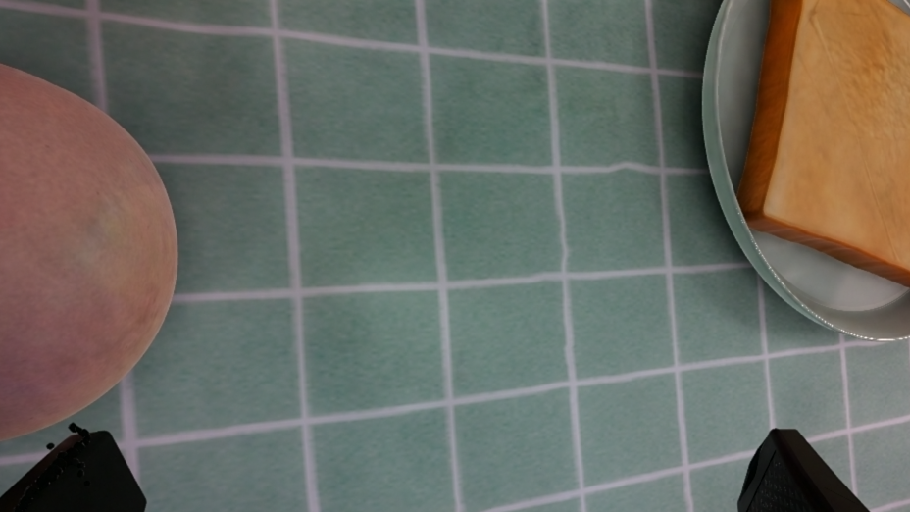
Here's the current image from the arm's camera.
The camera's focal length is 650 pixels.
> Side offset from my fingertips to the toasted bread @ 821,169? Spell it out.
right one hundred thirty-seven millimetres
> Which way should the end effector shift to line up with point 511,43, left or right?
right
> What's the fingertip-to-target distance if the target is point 563,212? Spell it out.
one hundred forty-eight millimetres
> If the gripper moves 200 millimetres in the direction it points, is it still short of the toasted bread @ 821,169, or not?
no
> Would the hand remain short of point 511,43 following a 300 millimetres forward move along its axis?
no
